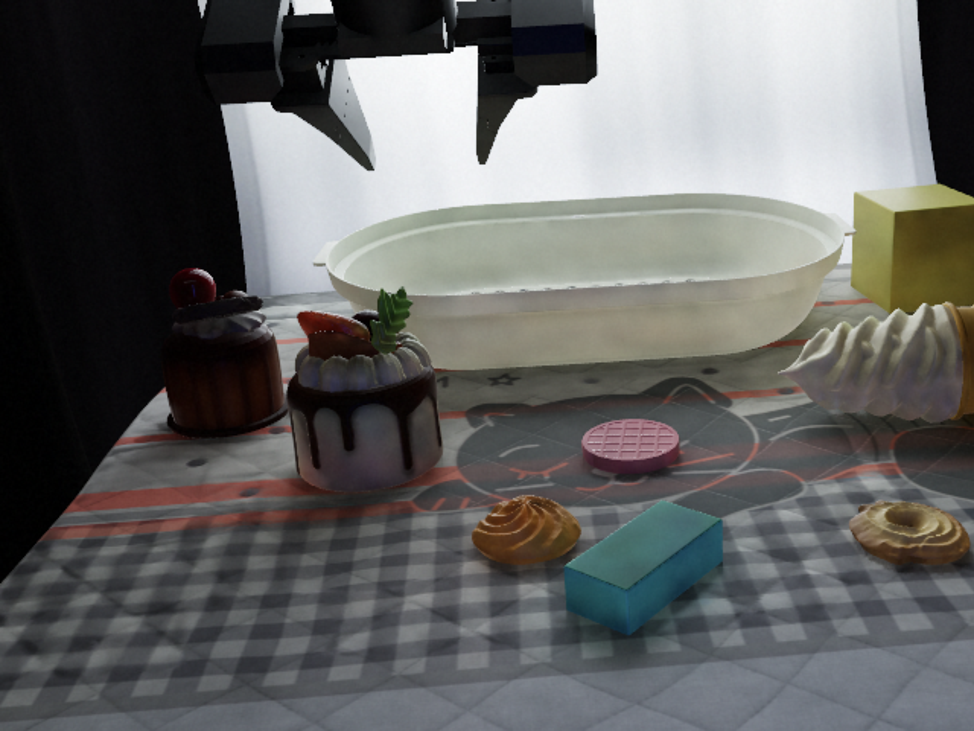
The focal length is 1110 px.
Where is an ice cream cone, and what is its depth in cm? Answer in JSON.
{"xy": [839, 367], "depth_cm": 50.6}
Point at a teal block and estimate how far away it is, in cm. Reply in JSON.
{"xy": [630, 584], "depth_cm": 37.2}
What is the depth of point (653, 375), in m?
0.598
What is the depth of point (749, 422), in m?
0.534
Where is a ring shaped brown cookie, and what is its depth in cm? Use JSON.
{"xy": [906, 526], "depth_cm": 42.8}
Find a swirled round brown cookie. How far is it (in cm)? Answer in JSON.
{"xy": [513, 535], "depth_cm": 42.3}
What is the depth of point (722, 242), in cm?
76.5
